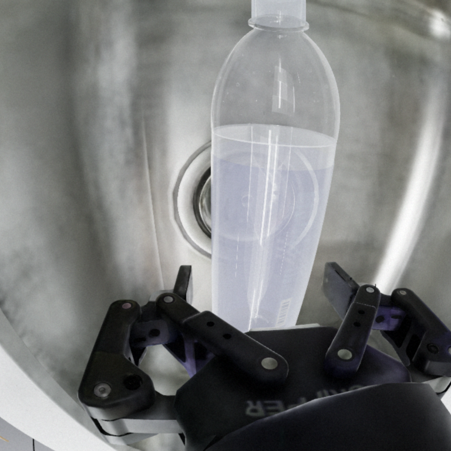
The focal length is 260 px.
Operator: what in-plane offset gets the end effector aligned with the point at (141, 51) in the wrist cam view
Robot: left: 77 mm and up: 146 mm
Operator: what in-plane offset gets the end effector aligned with the point at (150, 236) in the wrist cam view
Robot: left: 82 mm and up: 5 mm
Operator: Project the fingertip-to-point at (141, 51) vector onto the approach axis: how long is it?
Robot: 18 mm
Operator: State whether the point at (187, 253) appears left or right of the gripper.
Robot: left
